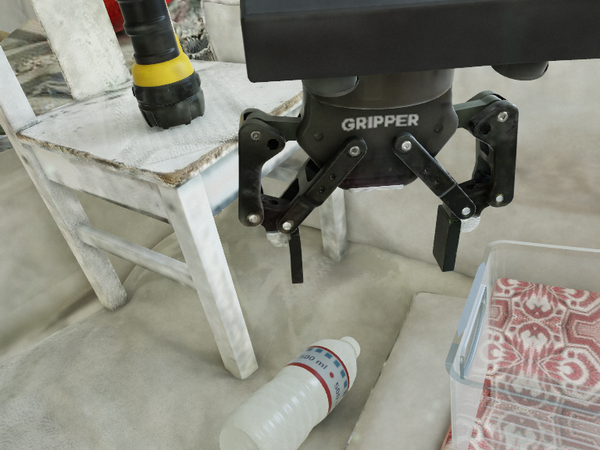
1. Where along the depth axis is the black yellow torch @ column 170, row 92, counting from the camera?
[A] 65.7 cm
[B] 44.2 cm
[B]
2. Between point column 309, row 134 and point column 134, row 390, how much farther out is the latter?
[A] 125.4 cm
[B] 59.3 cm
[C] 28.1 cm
[C]
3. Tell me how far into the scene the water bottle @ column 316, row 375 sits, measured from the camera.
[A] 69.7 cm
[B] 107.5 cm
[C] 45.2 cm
[C]
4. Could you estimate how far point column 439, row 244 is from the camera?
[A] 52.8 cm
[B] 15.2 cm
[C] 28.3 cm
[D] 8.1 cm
[C]
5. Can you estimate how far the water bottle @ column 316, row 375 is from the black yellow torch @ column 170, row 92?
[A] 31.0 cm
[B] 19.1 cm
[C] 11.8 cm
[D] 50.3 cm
[A]
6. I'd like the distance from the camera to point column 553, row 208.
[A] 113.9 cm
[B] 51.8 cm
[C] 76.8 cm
[B]
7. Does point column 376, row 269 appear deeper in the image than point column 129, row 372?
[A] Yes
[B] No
[A]
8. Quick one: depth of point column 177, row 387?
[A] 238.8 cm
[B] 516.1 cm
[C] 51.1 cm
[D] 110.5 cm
[C]
